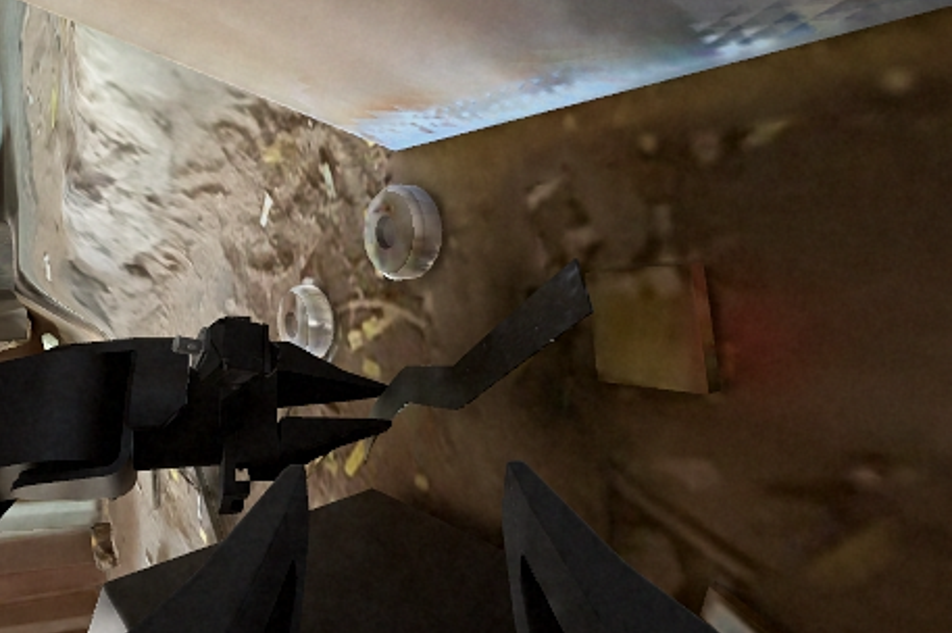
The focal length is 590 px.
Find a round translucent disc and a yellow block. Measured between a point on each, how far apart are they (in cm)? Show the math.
Round translucent disc: pixel (405, 234), depth ≈ 46.3 cm
Yellow block: pixel (678, 340), depth ≈ 31.3 cm
Difference across the image ≈ 16.0 cm
Depth difference = 46.3 - 31.3 = 15.0 cm
Total distance = √(difference across the image² + depth difference²) = √(16.0² + 15.0²) = 21.9 cm
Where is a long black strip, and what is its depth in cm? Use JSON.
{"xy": [503, 348], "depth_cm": 24.6}
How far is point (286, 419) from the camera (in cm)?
32.6
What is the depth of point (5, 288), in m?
1.115
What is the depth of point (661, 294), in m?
0.319
